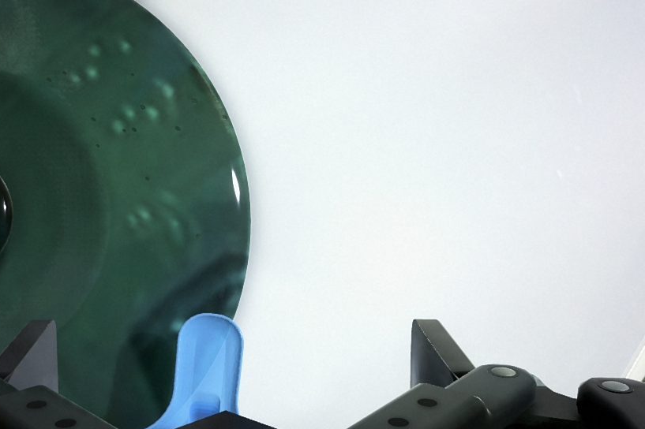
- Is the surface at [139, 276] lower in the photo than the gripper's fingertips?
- No.
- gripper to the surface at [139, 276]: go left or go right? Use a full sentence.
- The surface at [139, 276] lies to the gripper's left.
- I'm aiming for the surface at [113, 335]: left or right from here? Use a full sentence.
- Horizontally, the surface at [113, 335] is offset from the gripper to the left.
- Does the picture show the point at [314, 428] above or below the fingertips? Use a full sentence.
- In the picture, the point at [314, 428] is below the fingertips.
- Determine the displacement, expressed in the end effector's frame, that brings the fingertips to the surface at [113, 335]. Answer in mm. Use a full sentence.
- Measured from the fingertips in the end effector's frame, the surface at [113, 335] lies 53 millimetres to the left, 41 millimetres down and 127 millimetres forward.
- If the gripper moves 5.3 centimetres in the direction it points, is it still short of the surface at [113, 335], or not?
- Yes
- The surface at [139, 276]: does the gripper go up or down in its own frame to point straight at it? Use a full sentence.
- For pointing at the surface at [139, 276], the required vertical shift in the gripper frame is down.
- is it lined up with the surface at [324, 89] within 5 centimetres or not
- No
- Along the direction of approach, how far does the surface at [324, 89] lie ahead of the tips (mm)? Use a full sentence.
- Moving straight along its axis, the tool tip reaches the level of the surface at [324, 89] after 169 millimetres.
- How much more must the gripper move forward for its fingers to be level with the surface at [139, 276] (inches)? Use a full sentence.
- The remaining forward travel before the fingers are even with the surface at [139, 276] is 5.3 inches.
